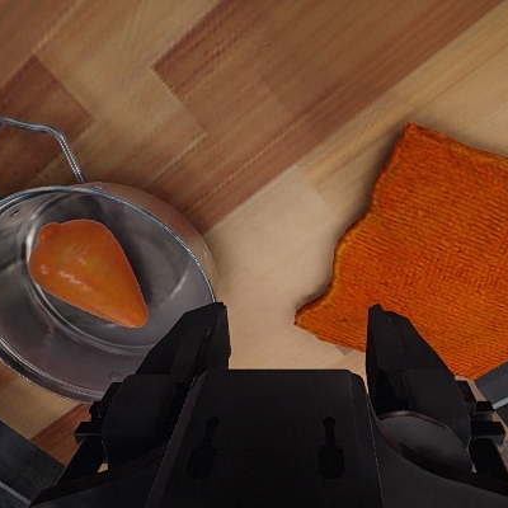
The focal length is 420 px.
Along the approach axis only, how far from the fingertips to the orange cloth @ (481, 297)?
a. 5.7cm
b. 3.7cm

b.

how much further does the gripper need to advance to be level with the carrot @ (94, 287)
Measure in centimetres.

2.3cm

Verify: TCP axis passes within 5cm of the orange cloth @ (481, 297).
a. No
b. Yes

a.

